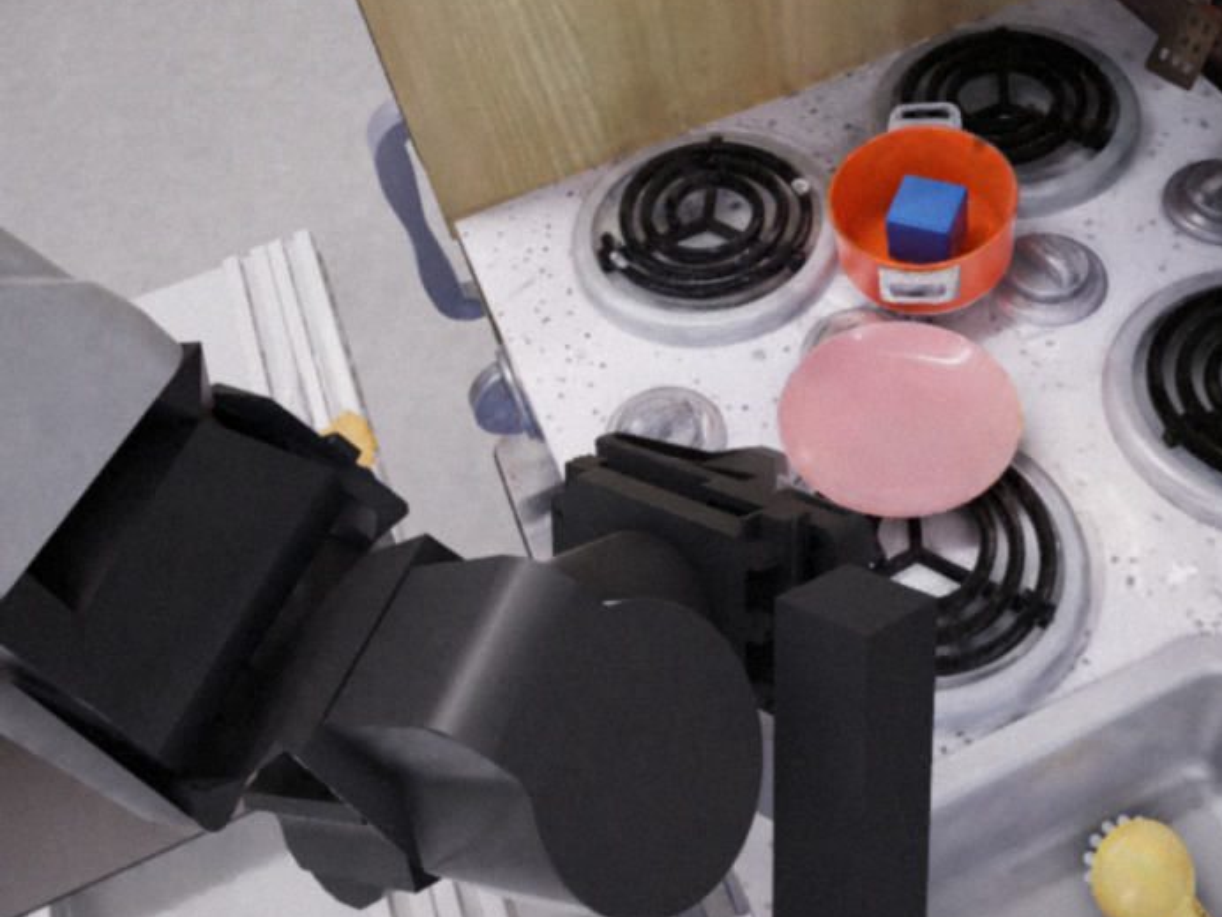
In reality, the pink plate at pixel x=949, y=439 is 9.8 cm wide.
Seen from the camera, the yellow dish brush lies at a depth of 47.1 cm.
